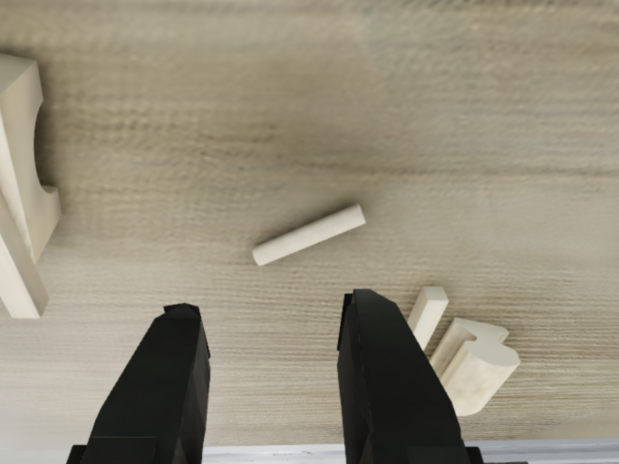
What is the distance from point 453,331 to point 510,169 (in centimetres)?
9.4

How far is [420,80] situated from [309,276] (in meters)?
0.10

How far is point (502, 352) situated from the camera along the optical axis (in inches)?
8.92

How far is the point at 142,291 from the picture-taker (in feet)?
0.66

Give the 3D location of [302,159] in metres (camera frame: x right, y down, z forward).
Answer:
(-0.003, -0.027, 0.168)

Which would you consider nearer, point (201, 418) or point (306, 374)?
point (201, 418)

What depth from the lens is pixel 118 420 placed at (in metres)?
0.07

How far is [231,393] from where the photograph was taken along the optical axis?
10.38 inches

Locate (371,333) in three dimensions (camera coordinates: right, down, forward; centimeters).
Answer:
(1.3, 2.2, 9.3)

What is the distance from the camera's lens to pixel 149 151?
159mm

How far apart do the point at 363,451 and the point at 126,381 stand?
0.05 metres

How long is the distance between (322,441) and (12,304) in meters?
0.24

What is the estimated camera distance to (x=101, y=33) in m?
0.13

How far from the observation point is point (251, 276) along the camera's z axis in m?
0.20

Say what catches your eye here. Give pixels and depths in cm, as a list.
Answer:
- round wooden stick [344, 216]: 17.8 cm

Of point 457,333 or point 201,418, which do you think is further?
point 457,333

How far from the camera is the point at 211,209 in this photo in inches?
6.98
